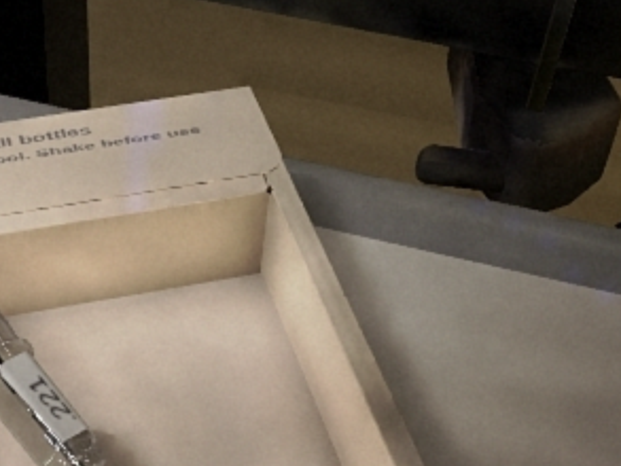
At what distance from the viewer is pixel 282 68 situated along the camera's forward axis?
1.552m

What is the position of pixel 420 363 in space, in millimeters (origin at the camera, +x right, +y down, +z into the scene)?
(25, 30, 320)

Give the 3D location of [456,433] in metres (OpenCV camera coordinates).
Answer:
(0.032, 0.043, 0.307)

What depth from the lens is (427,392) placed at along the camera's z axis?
31.4 cm

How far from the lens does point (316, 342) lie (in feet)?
0.984

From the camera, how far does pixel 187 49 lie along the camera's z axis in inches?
61.51

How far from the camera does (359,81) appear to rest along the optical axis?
1.547 m

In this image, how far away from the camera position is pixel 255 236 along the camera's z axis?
0.324 m

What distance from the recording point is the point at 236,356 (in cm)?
31.4

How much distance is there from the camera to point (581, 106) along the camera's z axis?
41.4cm

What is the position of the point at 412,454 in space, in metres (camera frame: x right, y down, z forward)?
(0.019, 0.042, 0.267)

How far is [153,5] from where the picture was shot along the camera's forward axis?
5.303 ft
